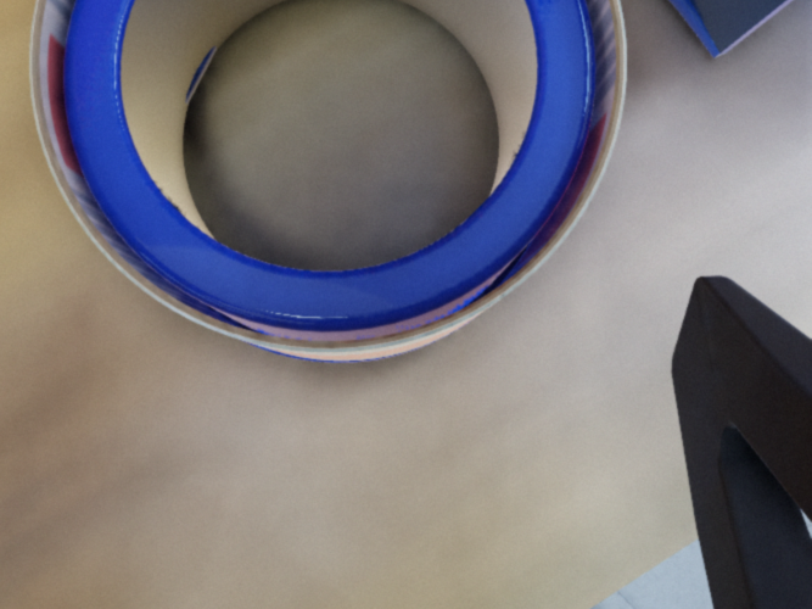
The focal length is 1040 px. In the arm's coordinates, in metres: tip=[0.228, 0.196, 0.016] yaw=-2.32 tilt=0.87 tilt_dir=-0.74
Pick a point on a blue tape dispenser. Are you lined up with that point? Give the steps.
Blue tape dispenser: pixel (132, 52)
Spot straight below the gripper: (270, 337)
Error right in the image ≈ -0.021 m
Error up in the image ≈ 0.040 m
Image right, in the arm's axes = (cos(yaw), sin(yaw)) = (cos(-2.32), sin(-2.32)) = (-0.681, -0.732)
Image up, in the arm's axes = (-sin(yaw), cos(yaw)) = (0.732, -0.681)
Move = error right × image right + error up × image up = -0.021 × (-0.681, -0.732) + 0.040 × (0.732, -0.681) = (0.044, -0.012) m
New position = tip + move = (0.228, 0.196) + (0.044, -0.012) = (0.272, 0.184) m
Distance to move = √(0.044² + (-0.012)²) = 0.046 m
Lined up (within 0.02 m)? 0.046 ≥ 0.02, so no
